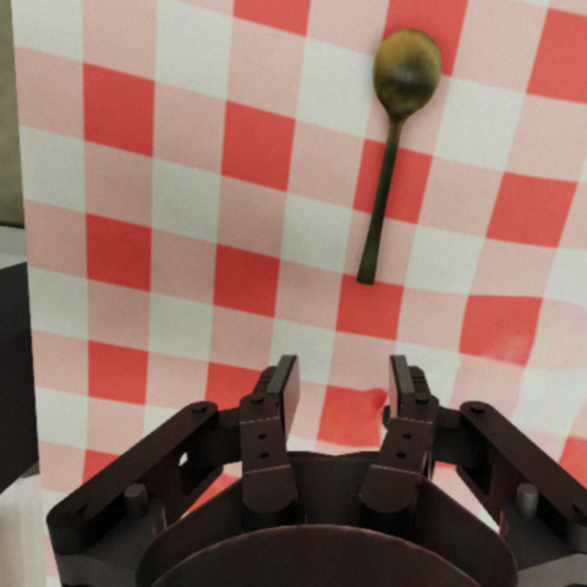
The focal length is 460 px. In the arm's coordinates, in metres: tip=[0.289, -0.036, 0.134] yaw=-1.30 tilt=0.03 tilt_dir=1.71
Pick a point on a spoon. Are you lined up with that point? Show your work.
Spoon: at (418, 55)
Going straight down, the gripper lands at: (352, 315)
Offset right in the image: about 0.036 m
Offset up in the image: about 0.144 m
Image right, in the arm's axes = (cos(yaw), sin(yaw)) = (cos(-1.30), sin(-1.30)) = (0.267, -0.964)
Image up, in the arm's axes = (-sin(yaw), cos(yaw)) = (0.964, 0.267)
Move = offset right * image right + offset up * image up = 0.036 * (0.267, -0.964) + 0.144 * (0.964, 0.267) = (0.148, 0.004) m
Goal = tip + move = (0.289, -0.036) + (0.148, 0.004) = (0.437, -0.032) m
Length of the move = sqrt(0.148^2 + 0.004^2) = 0.148 m
Lined up (within 0.02 m)? 0.148 >= 0.02, so no
